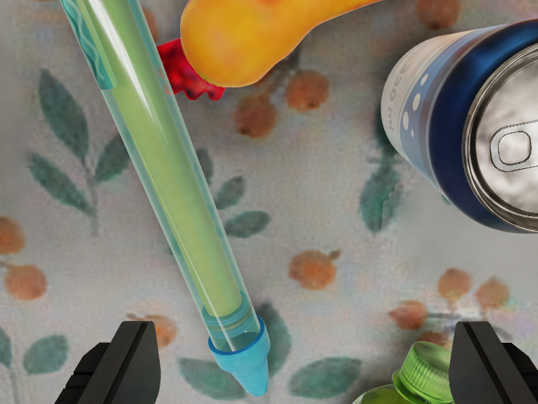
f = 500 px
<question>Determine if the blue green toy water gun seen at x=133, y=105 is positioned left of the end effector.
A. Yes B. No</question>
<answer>A</answer>
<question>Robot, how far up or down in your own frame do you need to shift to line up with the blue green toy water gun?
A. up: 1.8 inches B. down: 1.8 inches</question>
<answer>A</answer>
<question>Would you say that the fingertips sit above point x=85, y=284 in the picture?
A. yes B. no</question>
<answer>B</answer>
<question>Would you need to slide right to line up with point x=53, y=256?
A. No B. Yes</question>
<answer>A</answer>
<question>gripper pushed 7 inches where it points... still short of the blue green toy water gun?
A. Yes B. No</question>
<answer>B</answer>
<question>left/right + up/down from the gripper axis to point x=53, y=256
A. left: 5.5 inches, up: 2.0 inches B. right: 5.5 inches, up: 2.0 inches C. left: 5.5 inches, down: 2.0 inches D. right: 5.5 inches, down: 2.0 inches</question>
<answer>C</answer>
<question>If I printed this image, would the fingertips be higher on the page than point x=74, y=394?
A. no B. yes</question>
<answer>B</answer>
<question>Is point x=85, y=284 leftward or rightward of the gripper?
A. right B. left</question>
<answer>B</answer>
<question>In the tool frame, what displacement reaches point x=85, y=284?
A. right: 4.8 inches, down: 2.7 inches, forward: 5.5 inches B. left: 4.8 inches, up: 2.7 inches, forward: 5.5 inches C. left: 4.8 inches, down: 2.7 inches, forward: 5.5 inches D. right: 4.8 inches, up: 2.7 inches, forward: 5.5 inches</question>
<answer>C</answer>
